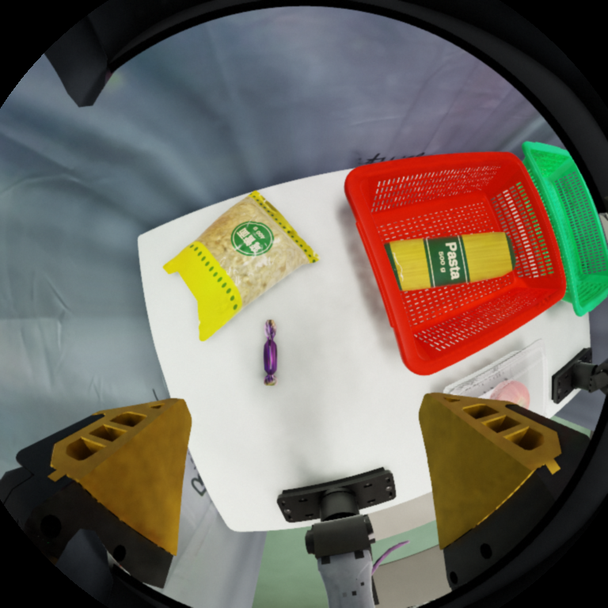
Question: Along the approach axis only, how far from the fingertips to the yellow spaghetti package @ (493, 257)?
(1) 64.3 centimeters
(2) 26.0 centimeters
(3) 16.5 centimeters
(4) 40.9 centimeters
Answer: 2

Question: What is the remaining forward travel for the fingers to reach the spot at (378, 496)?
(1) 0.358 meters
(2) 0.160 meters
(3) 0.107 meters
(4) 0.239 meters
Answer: 3

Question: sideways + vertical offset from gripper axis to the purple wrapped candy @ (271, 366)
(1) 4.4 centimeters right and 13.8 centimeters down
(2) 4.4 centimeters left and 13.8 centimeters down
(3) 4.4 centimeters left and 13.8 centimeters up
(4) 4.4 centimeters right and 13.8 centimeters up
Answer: 2

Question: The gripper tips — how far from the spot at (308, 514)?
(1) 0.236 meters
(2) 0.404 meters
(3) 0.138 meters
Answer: 2

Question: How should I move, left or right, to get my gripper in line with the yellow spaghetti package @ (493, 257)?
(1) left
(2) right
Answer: 2

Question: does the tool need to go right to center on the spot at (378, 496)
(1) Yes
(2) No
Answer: 1

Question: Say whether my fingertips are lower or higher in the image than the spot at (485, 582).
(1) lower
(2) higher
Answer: 2

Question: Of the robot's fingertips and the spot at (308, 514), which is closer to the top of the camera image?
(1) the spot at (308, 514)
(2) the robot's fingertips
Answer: 2

